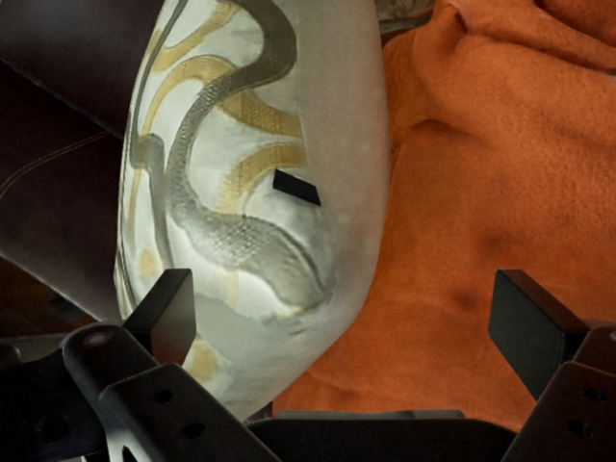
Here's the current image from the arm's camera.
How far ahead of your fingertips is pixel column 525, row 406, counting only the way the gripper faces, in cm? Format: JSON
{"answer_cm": 13.1}
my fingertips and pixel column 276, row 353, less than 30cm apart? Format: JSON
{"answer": true}
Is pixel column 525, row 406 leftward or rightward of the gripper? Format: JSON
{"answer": "right"}
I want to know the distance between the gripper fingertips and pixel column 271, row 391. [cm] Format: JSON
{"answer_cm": 26.7}
